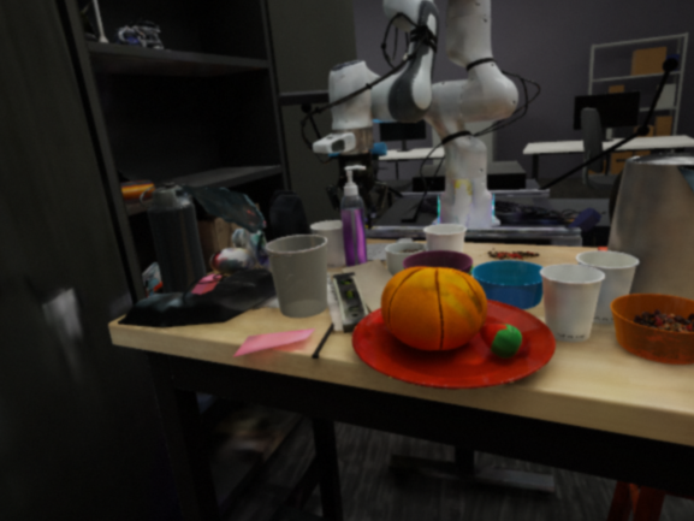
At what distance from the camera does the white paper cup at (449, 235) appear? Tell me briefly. The white paper cup at (449, 235) sits 83.9 cm from the camera.
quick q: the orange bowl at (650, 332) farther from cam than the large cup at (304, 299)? no
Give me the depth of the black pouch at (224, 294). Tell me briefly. Along the camera's viewing axis, the black pouch at (224, 294) is 80.5 cm out.
